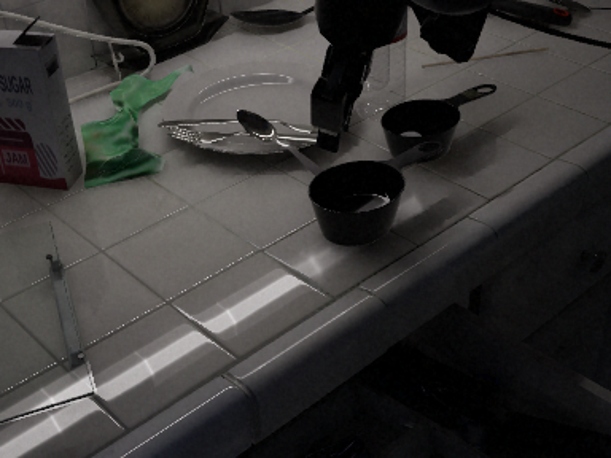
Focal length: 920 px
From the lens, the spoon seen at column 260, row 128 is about 1.020 m away.
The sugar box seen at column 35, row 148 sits 0.973 m from the camera.
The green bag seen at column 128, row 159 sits 1.021 m from the camera.
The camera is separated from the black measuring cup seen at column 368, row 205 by 0.918 m.
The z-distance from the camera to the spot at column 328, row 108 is 0.758 m.
